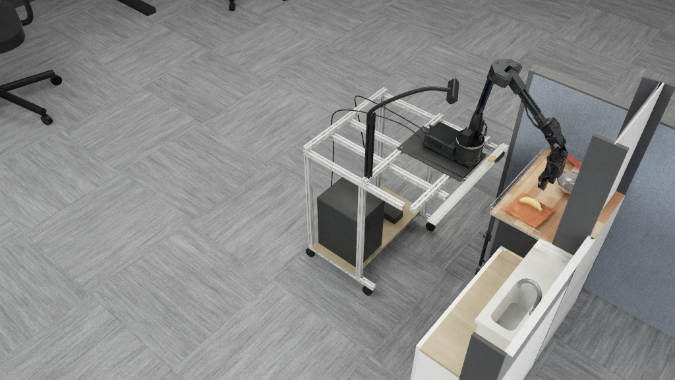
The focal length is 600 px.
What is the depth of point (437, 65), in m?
3.535
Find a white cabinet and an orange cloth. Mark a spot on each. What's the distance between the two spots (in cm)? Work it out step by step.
White cabinet: at (433, 328), depth ~ 170.9 cm
Orange cloth: at (527, 214), depth ~ 185.5 cm
Difference in the image plane ~ 44.3 cm
Depth difference = 185.5 - 170.9 = 14.6 cm
Straight-line distance = sqrt(difference in the image plane**2 + depth difference**2) = sqrt(44.3**2 + 14.6**2) = 46.6 cm
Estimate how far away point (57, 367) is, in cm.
215.1
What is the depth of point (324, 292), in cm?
238.3
